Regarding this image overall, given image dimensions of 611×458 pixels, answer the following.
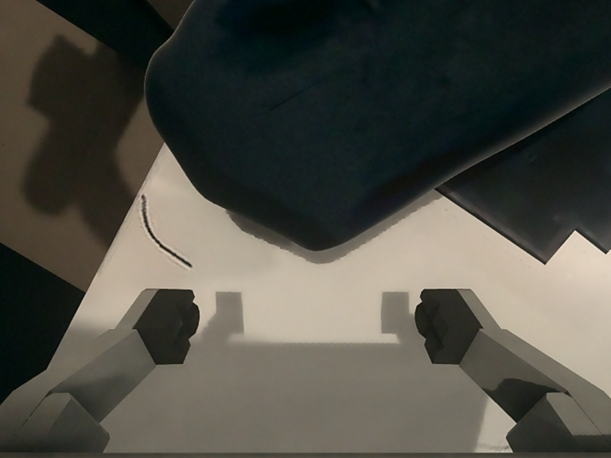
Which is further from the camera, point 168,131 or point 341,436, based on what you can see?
point 341,436

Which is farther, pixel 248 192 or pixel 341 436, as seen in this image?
pixel 341 436

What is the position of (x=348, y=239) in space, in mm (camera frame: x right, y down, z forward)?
(15, 4, 92)

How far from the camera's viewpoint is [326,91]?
0.069 meters

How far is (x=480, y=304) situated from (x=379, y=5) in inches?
3.53

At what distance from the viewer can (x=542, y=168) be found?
0.433 ft

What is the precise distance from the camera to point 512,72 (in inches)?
2.86

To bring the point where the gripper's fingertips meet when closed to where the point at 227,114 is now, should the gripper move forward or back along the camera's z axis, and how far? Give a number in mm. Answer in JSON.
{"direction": "back", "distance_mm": 22}

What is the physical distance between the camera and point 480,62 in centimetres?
7.2

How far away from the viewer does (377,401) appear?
0.533ft

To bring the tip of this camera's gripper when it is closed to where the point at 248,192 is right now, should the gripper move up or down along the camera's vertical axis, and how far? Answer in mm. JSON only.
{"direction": "up", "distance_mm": 36}

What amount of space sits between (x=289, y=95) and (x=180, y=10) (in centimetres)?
100.8

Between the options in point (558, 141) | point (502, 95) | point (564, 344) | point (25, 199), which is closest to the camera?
point (502, 95)

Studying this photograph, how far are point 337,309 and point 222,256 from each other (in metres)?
0.072

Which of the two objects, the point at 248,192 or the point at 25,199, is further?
the point at 25,199

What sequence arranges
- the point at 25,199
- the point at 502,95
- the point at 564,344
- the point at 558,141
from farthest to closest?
the point at 25,199 > the point at 564,344 > the point at 558,141 > the point at 502,95

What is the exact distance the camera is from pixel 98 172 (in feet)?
2.874

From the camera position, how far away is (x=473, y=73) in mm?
73

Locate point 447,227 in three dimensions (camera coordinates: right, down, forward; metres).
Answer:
(0.076, -0.001, 0.139)

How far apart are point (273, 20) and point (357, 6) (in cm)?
2.3

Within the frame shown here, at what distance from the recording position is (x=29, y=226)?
0.917m

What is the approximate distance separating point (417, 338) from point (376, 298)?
36 millimetres

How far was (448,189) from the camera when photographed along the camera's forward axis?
0.441ft

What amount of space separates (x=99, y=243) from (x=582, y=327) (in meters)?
1.190

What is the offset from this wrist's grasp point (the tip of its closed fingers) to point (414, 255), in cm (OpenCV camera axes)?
(5.9, -1.0, 5.0)

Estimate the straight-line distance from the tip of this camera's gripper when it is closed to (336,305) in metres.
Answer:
0.062

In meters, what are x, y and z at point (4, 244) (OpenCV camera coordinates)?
(-1.081, 0.056, 0.931)
